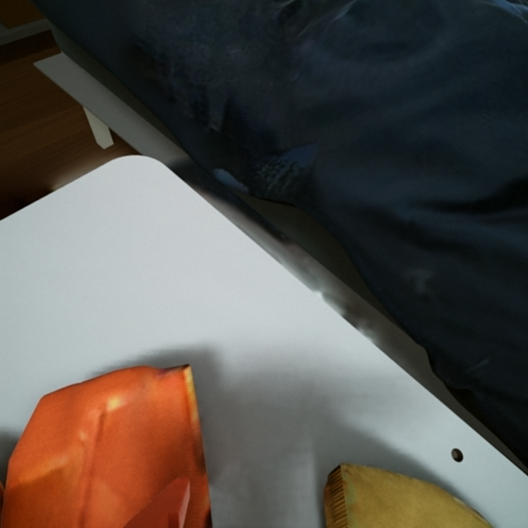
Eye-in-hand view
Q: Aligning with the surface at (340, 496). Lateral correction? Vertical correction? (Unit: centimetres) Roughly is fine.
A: 3 cm right / 5 cm down.
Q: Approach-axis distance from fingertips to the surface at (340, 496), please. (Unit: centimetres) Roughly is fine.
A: 6 cm.
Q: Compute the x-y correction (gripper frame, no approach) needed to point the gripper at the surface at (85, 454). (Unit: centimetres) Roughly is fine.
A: 7 cm left / 3 cm down.
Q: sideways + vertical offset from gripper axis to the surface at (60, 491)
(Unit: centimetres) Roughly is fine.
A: 7 cm left / 4 cm down.
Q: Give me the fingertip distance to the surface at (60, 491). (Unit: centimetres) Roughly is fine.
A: 10 cm.
